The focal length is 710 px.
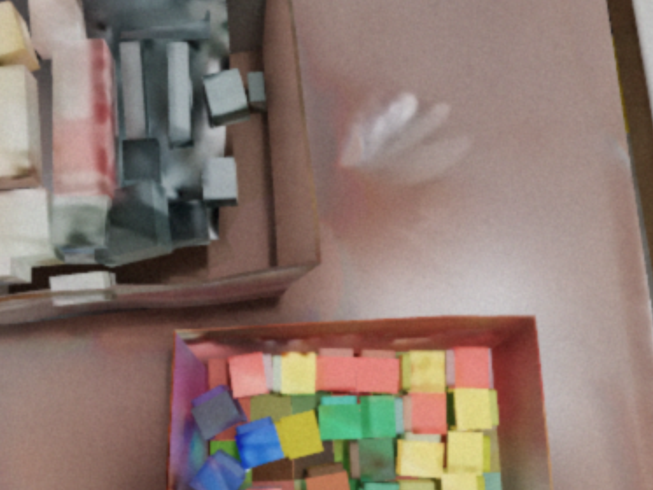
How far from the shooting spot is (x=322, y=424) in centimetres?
25.3

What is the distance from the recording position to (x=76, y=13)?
25.5cm

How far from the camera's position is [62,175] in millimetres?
238

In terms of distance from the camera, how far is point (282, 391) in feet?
0.837

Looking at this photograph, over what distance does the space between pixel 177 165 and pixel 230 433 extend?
0.332 ft

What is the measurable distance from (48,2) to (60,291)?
0.104 metres

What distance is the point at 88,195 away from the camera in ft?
0.791

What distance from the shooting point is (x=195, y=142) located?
0.264m

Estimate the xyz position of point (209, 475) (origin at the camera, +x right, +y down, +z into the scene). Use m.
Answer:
(-0.042, 0.082, 0.247)

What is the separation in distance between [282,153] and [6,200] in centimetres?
9.8

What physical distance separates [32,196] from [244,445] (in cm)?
11.2

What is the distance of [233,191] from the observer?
0.823 ft

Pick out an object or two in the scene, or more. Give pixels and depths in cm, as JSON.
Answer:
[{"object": "blue block", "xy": [263, 431], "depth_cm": 25.1}, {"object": "grey block", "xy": [221, 91], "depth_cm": 25.7}, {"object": "pink block", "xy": [83, 74], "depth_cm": 24.6}]

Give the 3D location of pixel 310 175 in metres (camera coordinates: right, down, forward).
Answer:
(-0.005, -0.022, 0.235)

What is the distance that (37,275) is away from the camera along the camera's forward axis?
0.293 metres
